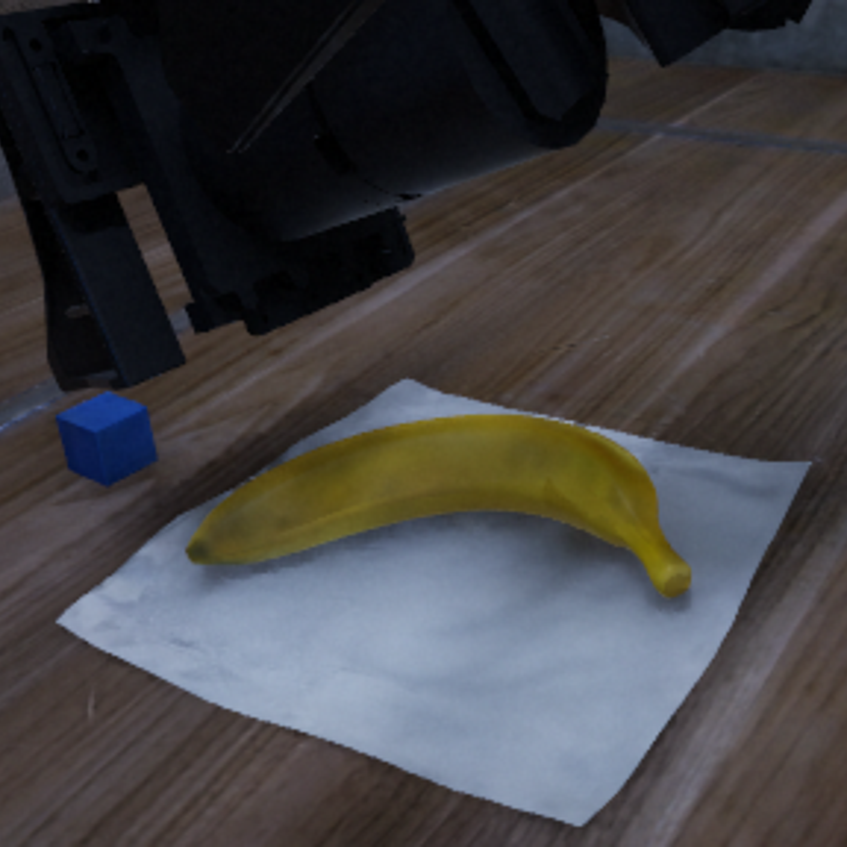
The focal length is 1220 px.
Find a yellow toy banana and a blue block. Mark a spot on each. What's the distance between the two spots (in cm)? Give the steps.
Yellow toy banana: at (333, 474), depth ≈ 42.7 cm
Blue block: at (95, 436), depth ≈ 47.6 cm
Difference across the image ≈ 10.2 cm
Depth difference = 47.6 - 42.7 = 4.9 cm
Total distance = √(difference across the image² + depth difference²) = √(10.2² + 4.9²) = 11.3 cm
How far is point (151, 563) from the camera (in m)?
0.436
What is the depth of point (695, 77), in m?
1.076
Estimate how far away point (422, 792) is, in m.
0.336
